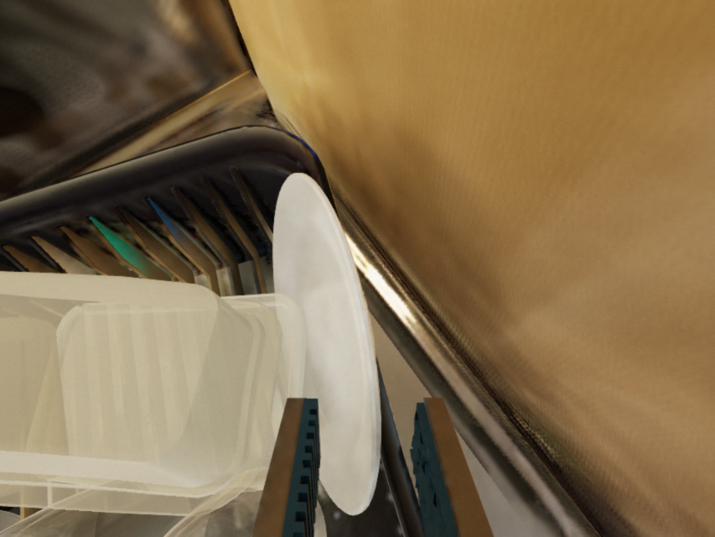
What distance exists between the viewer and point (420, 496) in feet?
0.32

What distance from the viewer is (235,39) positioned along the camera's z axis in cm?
27.4

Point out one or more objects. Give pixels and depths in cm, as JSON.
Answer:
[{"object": "translucent plastic container", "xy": [91, 370], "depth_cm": 13.5}, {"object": "white plate", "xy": [345, 433], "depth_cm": 15.7}]

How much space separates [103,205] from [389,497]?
0.756 ft

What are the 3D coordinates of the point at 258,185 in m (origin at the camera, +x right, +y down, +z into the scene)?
(-0.058, -0.048, 0.204)

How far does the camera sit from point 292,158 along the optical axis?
17.8 cm

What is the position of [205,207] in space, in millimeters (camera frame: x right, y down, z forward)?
(-90, -36, 209)

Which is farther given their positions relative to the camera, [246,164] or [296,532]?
[246,164]

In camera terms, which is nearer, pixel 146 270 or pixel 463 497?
pixel 463 497

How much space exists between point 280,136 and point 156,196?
76mm

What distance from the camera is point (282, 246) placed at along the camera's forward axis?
20.7 centimetres

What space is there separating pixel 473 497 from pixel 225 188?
0.605 feet

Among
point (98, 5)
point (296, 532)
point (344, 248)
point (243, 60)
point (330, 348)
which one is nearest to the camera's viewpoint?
point (296, 532)

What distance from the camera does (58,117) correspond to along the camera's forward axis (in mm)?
242

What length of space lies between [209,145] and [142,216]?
0.06 meters

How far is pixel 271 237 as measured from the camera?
0.781 feet

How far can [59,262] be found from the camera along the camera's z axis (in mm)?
202

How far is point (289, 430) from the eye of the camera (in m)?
0.09
